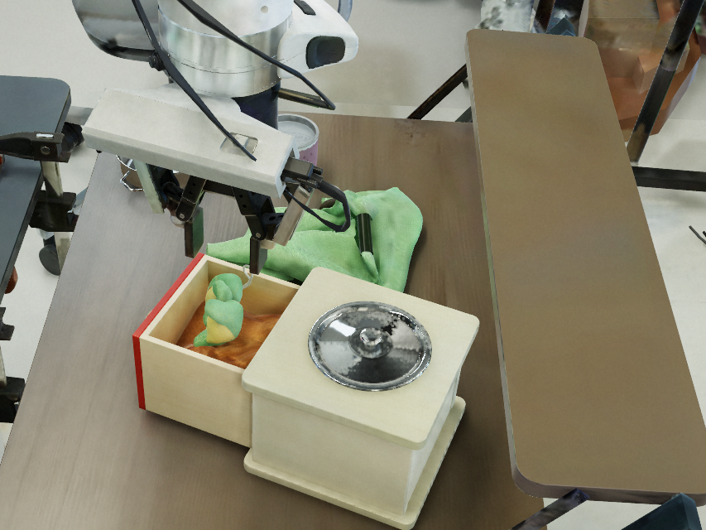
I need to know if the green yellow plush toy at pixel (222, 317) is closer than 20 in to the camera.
no
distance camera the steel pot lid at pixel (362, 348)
around 34.6 in
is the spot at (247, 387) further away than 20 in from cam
yes
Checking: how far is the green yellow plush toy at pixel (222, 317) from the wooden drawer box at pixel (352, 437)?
around 5.7 in
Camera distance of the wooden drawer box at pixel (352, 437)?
around 33.5 in
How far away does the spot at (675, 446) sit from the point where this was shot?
around 31.8 in
